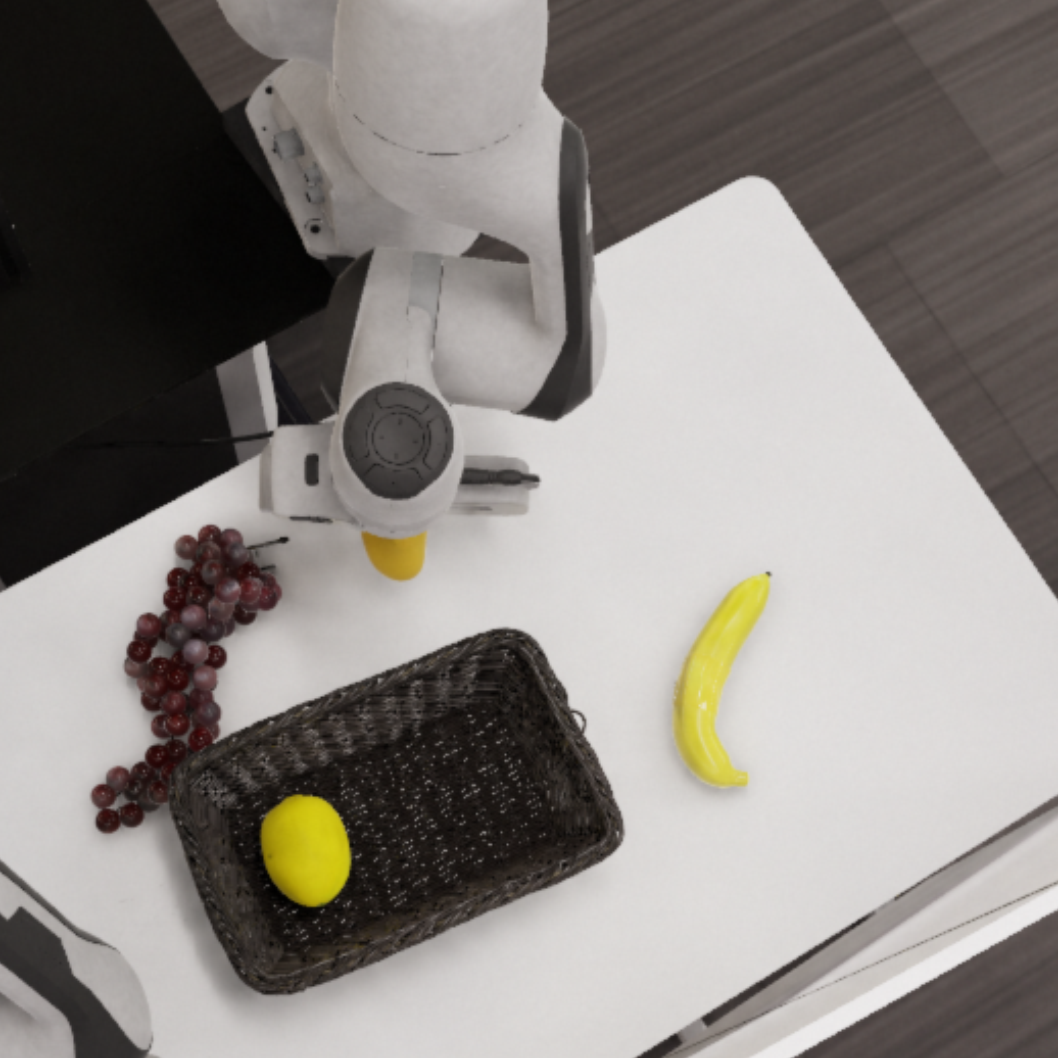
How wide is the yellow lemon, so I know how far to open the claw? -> 6 cm
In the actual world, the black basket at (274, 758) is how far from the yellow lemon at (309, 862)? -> 9 cm
